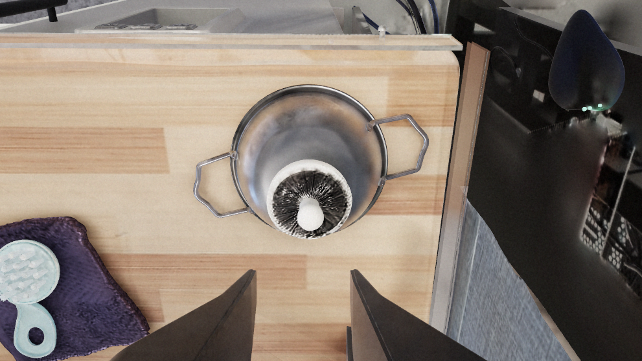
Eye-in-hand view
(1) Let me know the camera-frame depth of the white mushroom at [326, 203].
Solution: Somewhere near 24.7 cm.
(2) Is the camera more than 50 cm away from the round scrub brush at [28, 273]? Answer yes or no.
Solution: no
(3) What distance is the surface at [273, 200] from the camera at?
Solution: 24.6 cm, roughly.
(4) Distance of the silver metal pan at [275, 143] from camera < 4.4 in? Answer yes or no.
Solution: no
